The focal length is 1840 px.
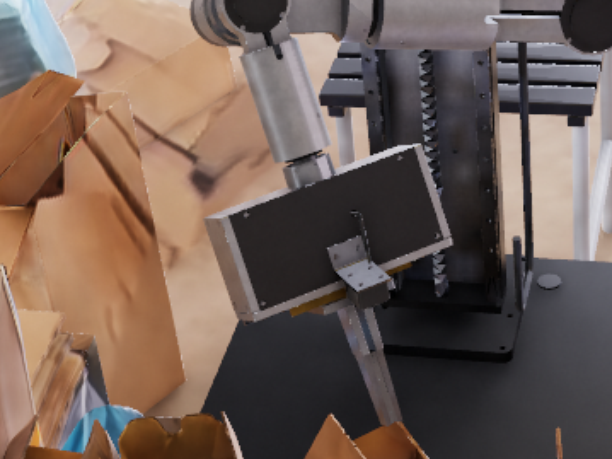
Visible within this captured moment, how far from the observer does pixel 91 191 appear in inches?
94.79

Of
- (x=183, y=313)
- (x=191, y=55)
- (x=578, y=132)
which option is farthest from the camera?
(x=191, y=55)

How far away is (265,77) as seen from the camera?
128.7cm

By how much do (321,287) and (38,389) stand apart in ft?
2.429

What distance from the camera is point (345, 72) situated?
241.8 cm

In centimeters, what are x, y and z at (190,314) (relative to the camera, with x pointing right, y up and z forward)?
(-17.7, -13.1, 280.7)

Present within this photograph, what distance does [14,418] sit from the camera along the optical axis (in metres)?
1.507

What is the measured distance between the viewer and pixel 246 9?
4.227 feet

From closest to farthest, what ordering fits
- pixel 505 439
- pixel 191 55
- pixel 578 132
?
pixel 505 439 → pixel 578 132 → pixel 191 55

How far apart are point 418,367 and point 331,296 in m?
0.821

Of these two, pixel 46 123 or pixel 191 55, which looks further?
pixel 191 55

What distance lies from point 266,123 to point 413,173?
112 mm

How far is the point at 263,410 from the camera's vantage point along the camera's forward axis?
2074 millimetres

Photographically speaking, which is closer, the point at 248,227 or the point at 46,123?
the point at 248,227

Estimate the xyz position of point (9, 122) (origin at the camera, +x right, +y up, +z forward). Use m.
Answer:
(-0.395, 0.143, 2.431)

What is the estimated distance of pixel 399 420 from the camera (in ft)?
4.380

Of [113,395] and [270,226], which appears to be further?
[113,395]

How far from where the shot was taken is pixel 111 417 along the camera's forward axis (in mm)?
2069

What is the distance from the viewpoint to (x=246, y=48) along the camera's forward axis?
129.8cm

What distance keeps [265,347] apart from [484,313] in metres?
0.263

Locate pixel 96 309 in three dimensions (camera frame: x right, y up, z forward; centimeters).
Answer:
(-28.4, -10.9, 248.2)

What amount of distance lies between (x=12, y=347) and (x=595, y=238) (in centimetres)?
123.9

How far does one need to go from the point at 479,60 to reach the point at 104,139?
651 millimetres
